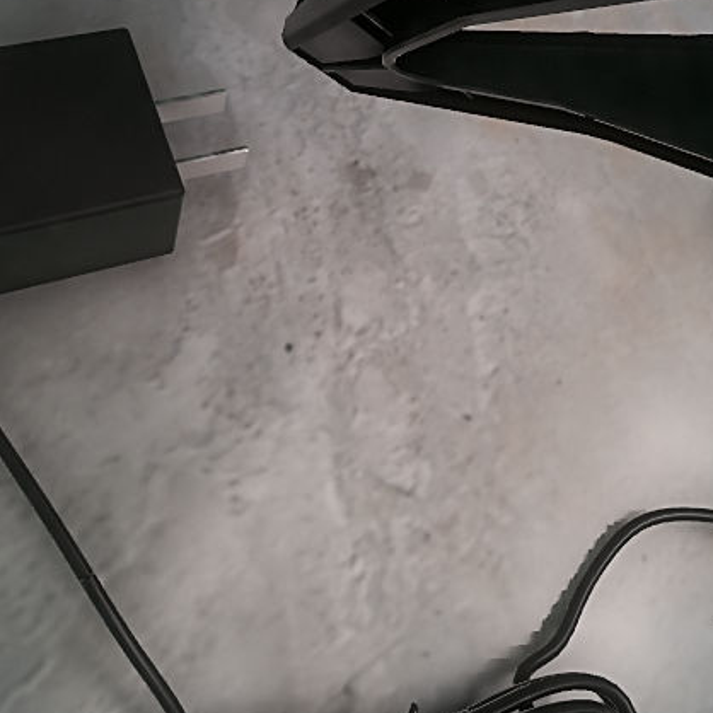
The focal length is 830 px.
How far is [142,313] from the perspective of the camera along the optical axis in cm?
15.1

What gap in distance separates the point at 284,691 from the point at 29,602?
43 millimetres

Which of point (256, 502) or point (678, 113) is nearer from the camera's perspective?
point (678, 113)

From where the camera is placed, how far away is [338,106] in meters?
0.177

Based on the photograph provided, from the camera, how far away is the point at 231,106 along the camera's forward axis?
16.9cm

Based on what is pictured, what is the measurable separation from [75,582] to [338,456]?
50 millimetres

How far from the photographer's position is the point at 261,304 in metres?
0.158

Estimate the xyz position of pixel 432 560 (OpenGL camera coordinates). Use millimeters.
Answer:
(13, -36, -152)

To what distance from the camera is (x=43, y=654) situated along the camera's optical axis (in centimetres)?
13.0

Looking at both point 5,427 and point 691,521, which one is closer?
point 5,427

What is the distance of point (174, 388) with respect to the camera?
5.83 inches

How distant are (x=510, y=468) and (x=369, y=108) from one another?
0.266 ft

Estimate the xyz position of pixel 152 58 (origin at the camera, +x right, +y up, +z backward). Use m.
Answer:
(-0.043, 0.062, -0.167)

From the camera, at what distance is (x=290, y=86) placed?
0.175 meters

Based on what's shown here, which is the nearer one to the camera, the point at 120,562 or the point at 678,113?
the point at 678,113

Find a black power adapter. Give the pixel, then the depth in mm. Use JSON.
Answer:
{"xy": [43, 197], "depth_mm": 125}

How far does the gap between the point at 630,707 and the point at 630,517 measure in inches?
1.51

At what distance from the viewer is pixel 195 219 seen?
159 millimetres
